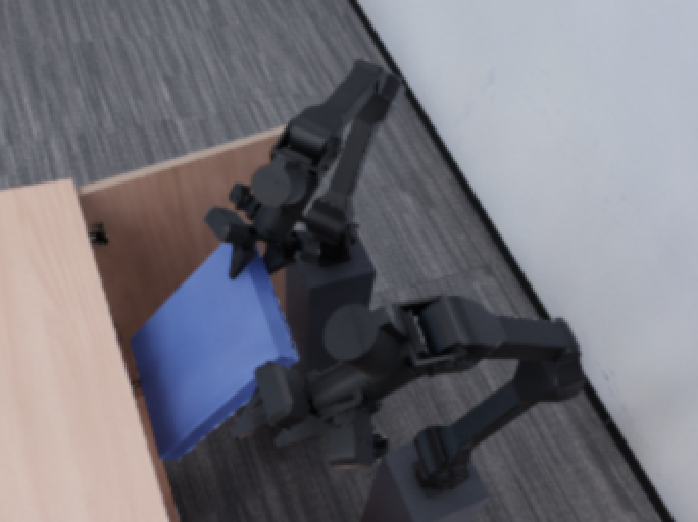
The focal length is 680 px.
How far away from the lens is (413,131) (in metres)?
2.779

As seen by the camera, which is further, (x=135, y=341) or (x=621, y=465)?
(x=621, y=465)

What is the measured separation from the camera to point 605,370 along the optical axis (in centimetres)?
197.9

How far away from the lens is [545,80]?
1963mm

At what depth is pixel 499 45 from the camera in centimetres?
216.0

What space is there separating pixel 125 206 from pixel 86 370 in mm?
405

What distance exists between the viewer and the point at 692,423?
165.5 cm

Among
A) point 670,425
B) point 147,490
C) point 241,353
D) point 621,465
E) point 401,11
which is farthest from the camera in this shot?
point 401,11

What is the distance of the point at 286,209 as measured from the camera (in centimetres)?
103.4

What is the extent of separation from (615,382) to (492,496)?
20.02 inches

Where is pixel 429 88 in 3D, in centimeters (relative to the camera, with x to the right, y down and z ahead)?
(32.3, -66.7, 269.2)

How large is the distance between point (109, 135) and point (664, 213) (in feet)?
6.311

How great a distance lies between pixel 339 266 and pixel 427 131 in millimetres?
1554

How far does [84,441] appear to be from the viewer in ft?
3.285

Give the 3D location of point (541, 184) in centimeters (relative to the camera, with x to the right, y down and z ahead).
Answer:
(60.9, -24.0, 209.5)

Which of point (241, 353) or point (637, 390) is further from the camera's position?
point (637, 390)

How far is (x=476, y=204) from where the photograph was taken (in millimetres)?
2529
